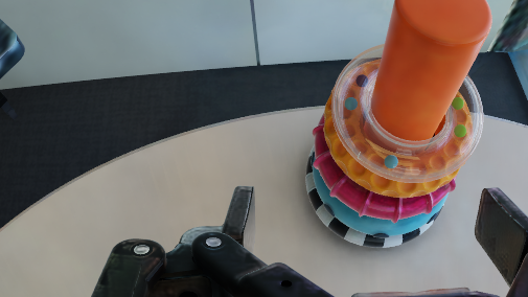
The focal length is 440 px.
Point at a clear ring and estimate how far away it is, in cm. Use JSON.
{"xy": [351, 91], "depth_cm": 22.2}
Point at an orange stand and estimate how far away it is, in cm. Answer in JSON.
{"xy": [437, 30], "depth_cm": 15.3}
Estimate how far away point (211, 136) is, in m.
0.348
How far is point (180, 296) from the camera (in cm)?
10.5
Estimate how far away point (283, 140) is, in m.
0.347
